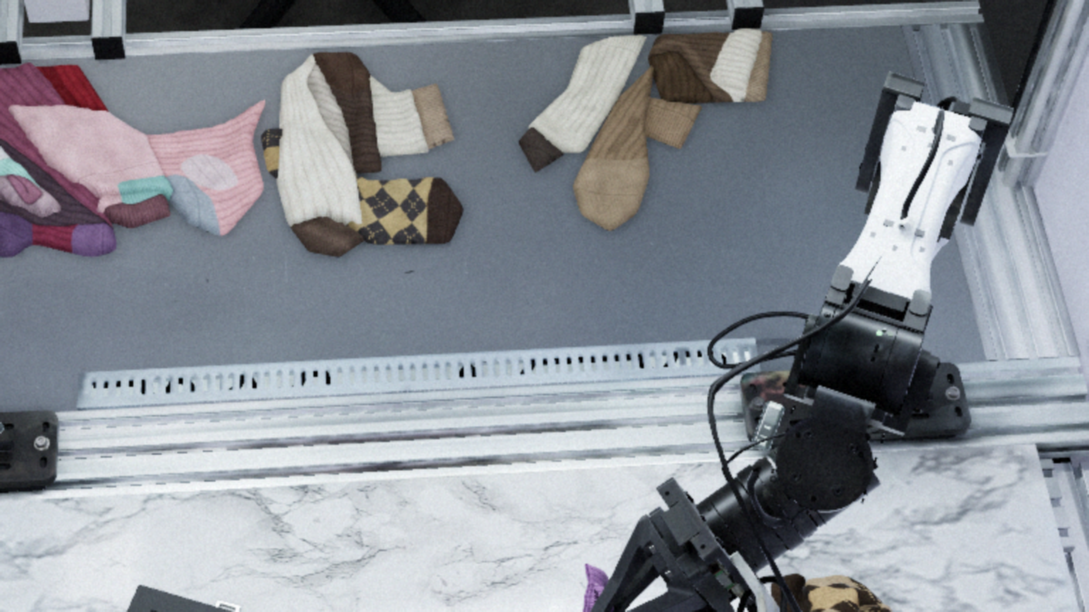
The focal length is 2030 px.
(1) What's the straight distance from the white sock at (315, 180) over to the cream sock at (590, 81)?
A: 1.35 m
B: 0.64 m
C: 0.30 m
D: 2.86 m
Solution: C
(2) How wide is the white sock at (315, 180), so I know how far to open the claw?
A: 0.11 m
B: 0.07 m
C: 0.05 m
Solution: B
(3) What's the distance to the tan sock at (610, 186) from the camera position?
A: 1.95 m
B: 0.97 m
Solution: A
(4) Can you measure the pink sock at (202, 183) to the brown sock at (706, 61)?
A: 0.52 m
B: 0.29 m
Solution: A
